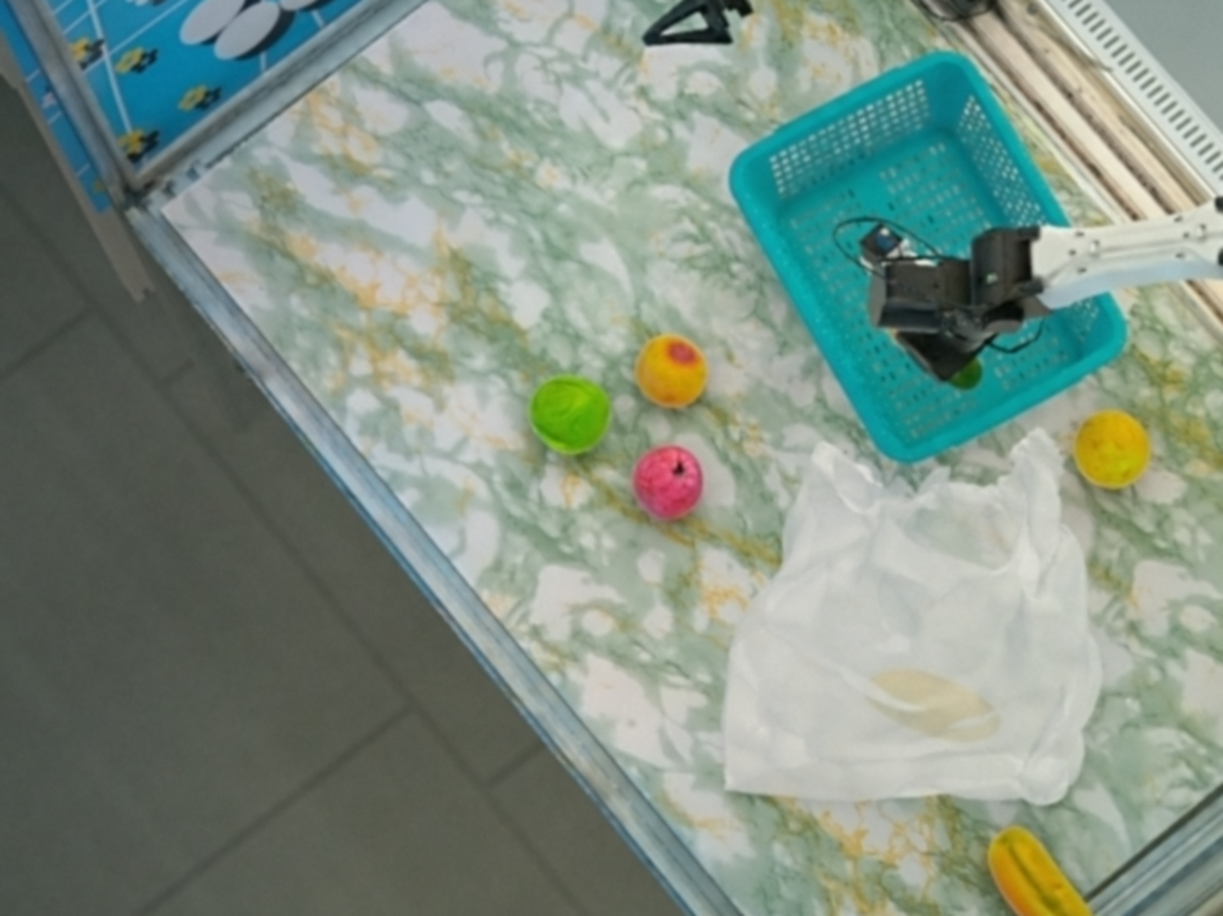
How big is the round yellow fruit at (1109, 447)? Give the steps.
Physical span ~ 7.4 cm
Edges: (1084, 422), (1139, 477)
Span in the image = sqrt((1139 - 1084)**2 + (477 - 422)**2) = 78 px
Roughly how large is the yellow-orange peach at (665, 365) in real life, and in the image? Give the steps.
Physical span ~ 7.0 cm
Edges: (645, 345), (696, 397)
Span in the image = sqrt((696 - 645)**2 + (397 - 345)**2) = 73 px
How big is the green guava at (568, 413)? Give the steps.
Physical span ~ 7.7 cm
Edges: (528, 413), (609, 413)
Span in the image = 609 - 528 = 81 px
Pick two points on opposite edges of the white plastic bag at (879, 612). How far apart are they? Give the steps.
Physical span ~ 33.0 cm
Edges: (745, 610), (1087, 616)
Span in the image = sqrt((1087 - 745)**2 + (616 - 610)**2) = 342 px
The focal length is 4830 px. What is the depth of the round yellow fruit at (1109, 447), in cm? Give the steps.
Distance from the camera = focal length * physical span / span in the image = 4830 * 7.4 / 78 = 458.2 cm
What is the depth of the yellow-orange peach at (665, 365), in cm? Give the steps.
Distance from the camera = focal length * physical span / span in the image = 4830 * 7.0 / 73 = 463.2 cm
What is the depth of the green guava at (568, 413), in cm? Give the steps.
Distance from the camera = focal length * physical span / span in the image = 4830 * 7.7 / 81 = 459.1 cm
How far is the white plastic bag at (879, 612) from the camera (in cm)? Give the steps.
Distance from the camera = focal length * physical span / span in the image = 4830 * 33.0 / 342 = 466.1 cm
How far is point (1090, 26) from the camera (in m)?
4.707
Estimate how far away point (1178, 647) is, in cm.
454.0
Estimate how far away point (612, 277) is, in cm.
465.7
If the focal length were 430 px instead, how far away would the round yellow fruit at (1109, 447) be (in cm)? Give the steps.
Distance from the camera = focal length * physical span / span in the image = 430 * 7.4 / 78 = 40.8 cm
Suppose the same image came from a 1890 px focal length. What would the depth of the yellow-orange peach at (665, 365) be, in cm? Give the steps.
Distance from the camera = focal length * physical span / span in the image = 1890 * 7.0 / 73 = 181.2 cm
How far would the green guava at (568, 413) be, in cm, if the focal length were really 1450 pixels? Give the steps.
Distance from the camera = focal length * physical span / span in the image = 1450 * 7.7 / 81 = 137.8 cm
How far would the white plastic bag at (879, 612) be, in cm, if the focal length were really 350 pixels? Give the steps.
Distance from the camera = focal length * physical span / span in the image = 350 * 33.0 / 342 = 33.8 cm
